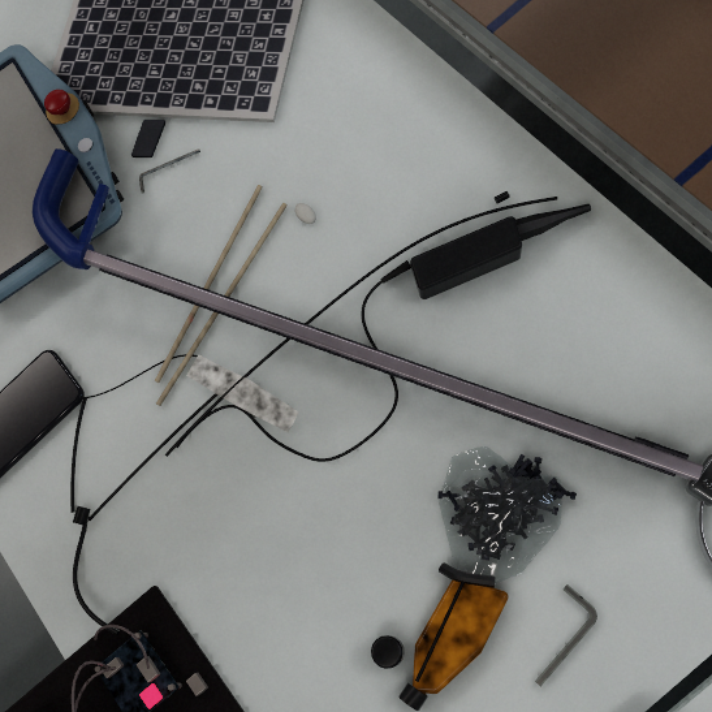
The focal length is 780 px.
Q: Compare the depth of the chequered board at column 180, row 34 and the long thin bar at column 61, row 244. Which is farther? Answer in a sentence.
A: The farther one is the chequered board.
Q: So how far away from us is the power brick at column 480, row 245 in this picture? Answer in a sentence.
A: It's about 76.8 cm away.
Q: What's the depth to the spot at column 238, row 706? Tell me briefly.
A: About 67.7 cm from the camera.
